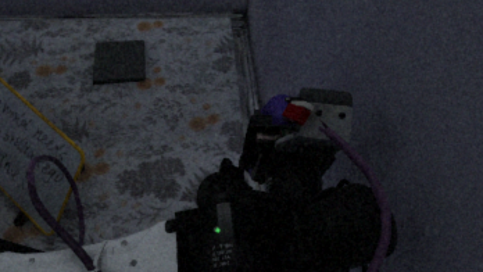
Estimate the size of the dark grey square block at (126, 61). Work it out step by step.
Physical size ≈ 13.1 cm
Opposite edges: (94, 63), (145, 60)
Size in the image = √((145 - 94)² + (63 - 60)²) = 51 px
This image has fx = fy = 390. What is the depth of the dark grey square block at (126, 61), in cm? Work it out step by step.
Distance from the camera = focal length × physical size / size in the image = 390 × 13.1 / 51 = 100.2 cm
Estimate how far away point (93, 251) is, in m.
0.327
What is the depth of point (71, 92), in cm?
97.7
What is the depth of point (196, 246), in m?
0.309
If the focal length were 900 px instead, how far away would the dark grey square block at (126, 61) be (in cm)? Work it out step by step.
Distance from the camera = focal length × physical size / size in the image = 900 × 13.1 / 51 = 231.2 cm
